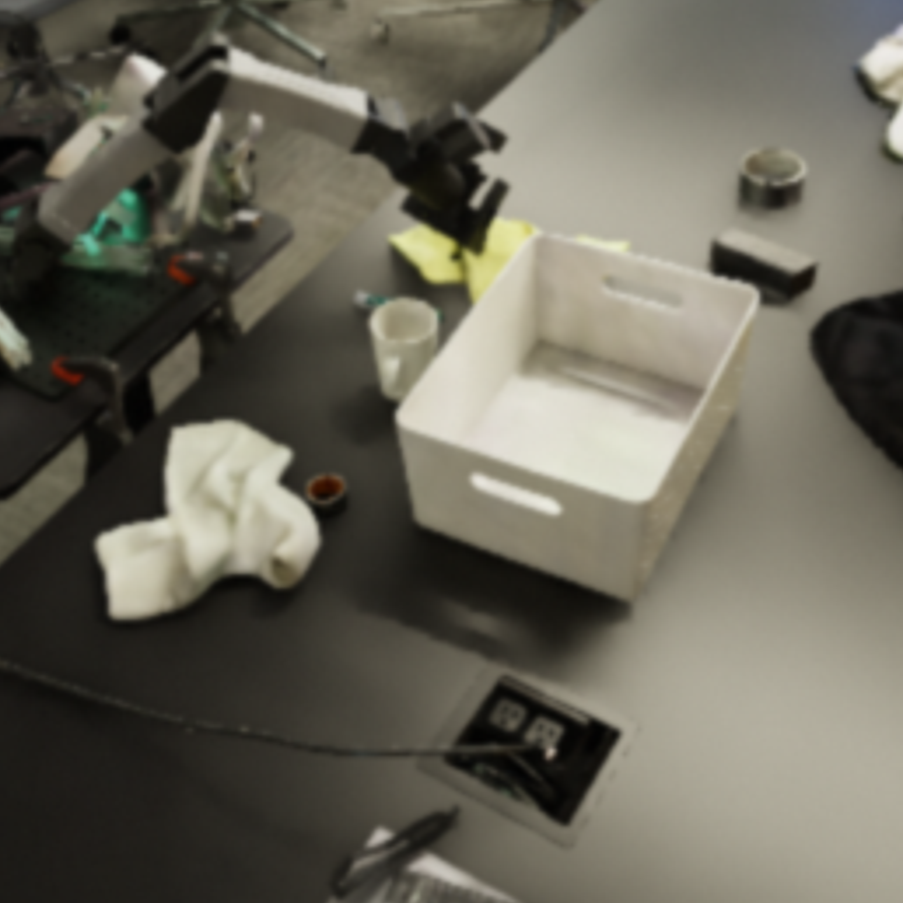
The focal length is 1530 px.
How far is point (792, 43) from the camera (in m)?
2.50
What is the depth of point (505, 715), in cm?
152.3
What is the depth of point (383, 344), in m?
1.82
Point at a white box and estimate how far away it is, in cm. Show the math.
Location: (491, 432)
Opposite edges: (441, 351), (709, 452)
Size in pixels = √((709 - 441)² + (452 - 351)²) = 286 px
Real size ≈ 31.8 cm
Distance from the camera = focal length · real size / size in pixels = 1530 · 31.8 / 286 = 170.1 cm
